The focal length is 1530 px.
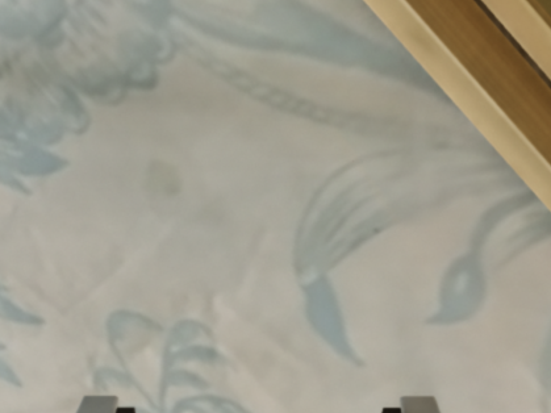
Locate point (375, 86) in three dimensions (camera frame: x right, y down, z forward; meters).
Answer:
(0.017, -0.021, 0.261)

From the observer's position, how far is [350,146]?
10.63 inches

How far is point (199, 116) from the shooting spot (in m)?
0.28

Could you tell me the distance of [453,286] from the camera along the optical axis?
0.28 meters

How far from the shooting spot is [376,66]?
0.849ft

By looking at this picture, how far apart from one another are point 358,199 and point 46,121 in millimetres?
64

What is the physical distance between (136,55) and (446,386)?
8.6cm

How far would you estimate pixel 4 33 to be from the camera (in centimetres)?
28.6

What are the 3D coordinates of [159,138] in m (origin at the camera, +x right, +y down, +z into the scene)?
(-0.022, -0.013, 0.286)

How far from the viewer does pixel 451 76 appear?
228 millimetres

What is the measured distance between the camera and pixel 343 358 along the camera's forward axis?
0.981 feet

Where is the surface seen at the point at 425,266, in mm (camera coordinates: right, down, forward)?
(27, 11, 279)

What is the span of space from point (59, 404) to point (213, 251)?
66mm

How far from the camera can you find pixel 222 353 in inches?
12.25

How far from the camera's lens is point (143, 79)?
280 mm
